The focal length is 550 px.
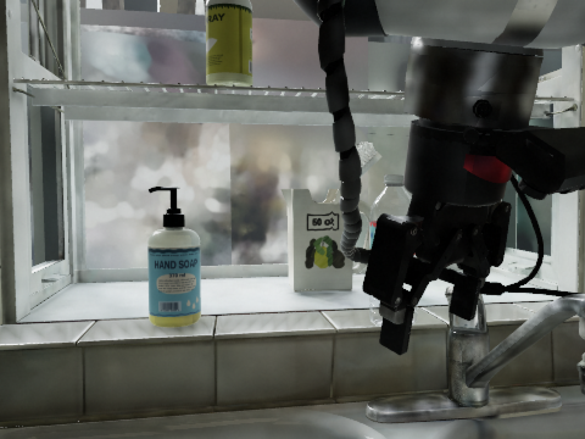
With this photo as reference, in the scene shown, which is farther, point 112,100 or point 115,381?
point 112,100

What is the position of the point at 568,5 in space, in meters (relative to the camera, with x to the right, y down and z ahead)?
(0.127, -0.098, 0.247)

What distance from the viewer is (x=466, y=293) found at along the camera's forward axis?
0.458 m

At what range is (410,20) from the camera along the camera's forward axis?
265mm

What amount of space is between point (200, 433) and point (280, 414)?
0.315ft

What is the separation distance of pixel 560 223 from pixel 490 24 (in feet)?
2.486

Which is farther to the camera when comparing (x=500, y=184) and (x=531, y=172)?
(x=500, y=184)

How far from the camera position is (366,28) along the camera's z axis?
274 millimetres

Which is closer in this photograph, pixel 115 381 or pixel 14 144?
pixel 115 381

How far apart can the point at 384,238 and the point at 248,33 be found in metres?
0.541

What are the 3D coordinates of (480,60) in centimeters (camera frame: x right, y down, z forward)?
(11.6, -9.8, 33.3)

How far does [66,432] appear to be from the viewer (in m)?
0.643

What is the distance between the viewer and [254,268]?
3.667 ft

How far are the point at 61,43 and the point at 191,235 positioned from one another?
0.548m

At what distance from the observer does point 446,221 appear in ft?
1.279

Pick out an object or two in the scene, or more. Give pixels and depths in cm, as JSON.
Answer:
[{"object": "wire shelf", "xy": [102, 103], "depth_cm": 84.3}, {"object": "silver faucet", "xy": [472, 399], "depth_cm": 64.2}, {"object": "blue soap pump bottle", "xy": [183, 303], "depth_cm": 72.6}]

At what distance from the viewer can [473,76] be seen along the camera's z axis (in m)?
0.337

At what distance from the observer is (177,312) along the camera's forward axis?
724 mm
